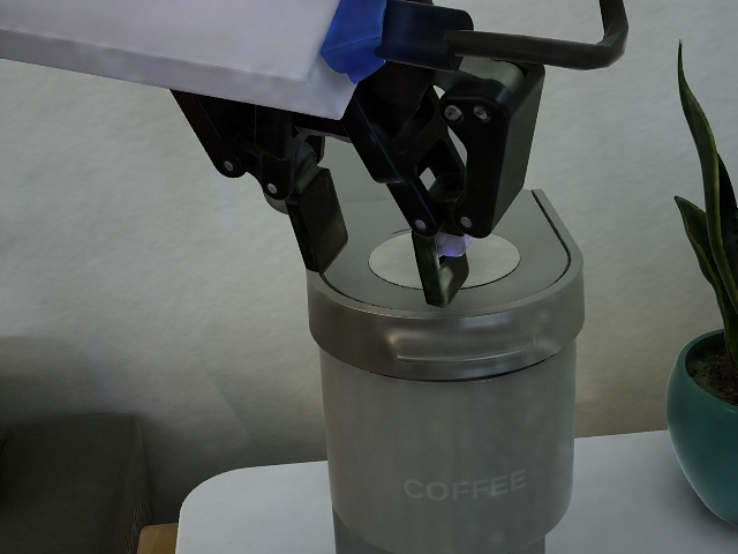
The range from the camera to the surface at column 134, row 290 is 104.6 centimeters.
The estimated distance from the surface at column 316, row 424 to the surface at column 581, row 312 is 68.3 centimeters.
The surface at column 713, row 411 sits 74.3 centimeters from the camera.
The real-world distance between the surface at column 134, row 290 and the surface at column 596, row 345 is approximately 43.6 centimeters.
